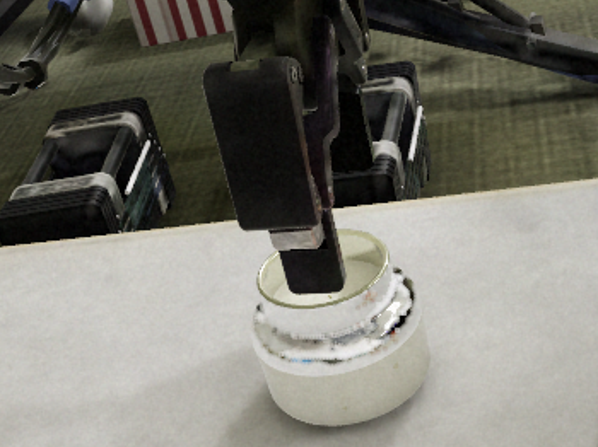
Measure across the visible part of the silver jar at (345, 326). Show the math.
Physical size ≈ 7.8 cm
Endpoints: (258, 359), (421, 299)
Size in the image = √((421 − 258)² + (359 − 299)²) = 174 px
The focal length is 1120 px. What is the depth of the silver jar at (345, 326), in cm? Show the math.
Distance from the camera = focal length × physical size ÷ size in the image = 1120 × 7.8 ÷ 174 = 50.2 cm
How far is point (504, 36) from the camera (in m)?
1.621
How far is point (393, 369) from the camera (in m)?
0.492
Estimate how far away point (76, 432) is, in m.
0.538
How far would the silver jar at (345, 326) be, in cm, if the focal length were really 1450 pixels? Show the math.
Distance from the camera = focal length × physical size ÷ size in the image = 1450 × 7.8 ÷ 174 = 65.0 cm
